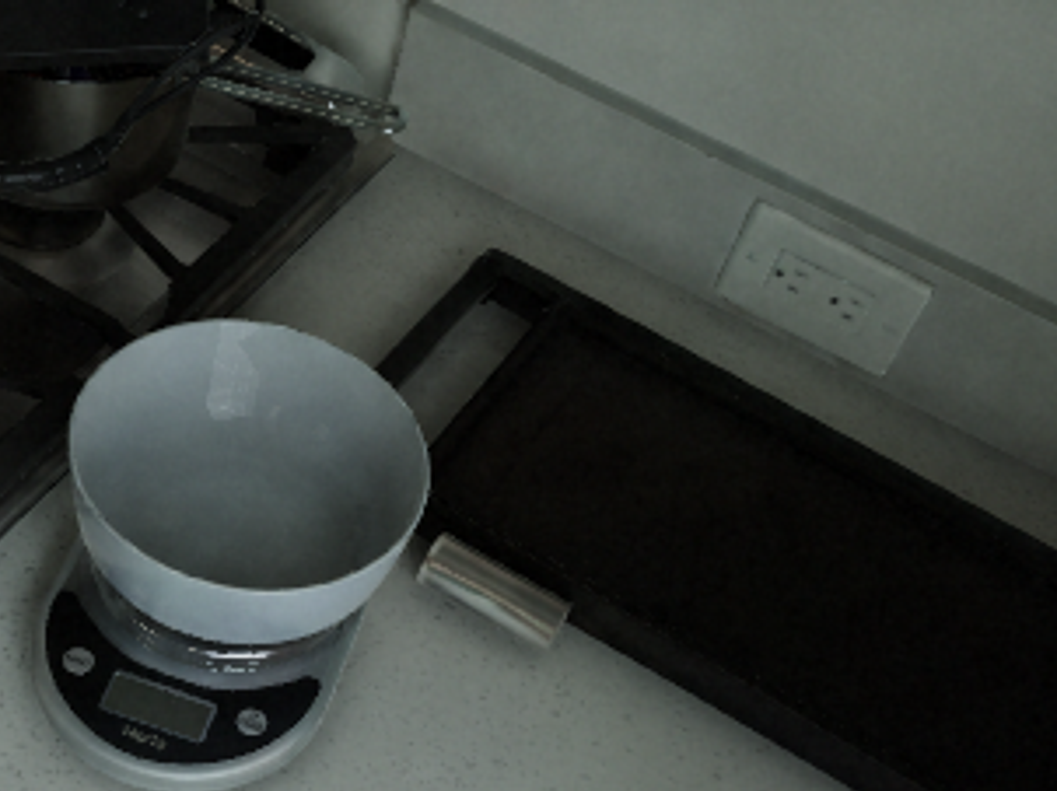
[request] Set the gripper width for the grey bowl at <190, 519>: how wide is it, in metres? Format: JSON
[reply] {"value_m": 0.180}
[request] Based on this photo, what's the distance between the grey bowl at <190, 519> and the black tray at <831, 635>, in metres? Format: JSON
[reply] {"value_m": 0.361}
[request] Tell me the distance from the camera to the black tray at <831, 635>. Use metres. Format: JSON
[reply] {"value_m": 0.902}
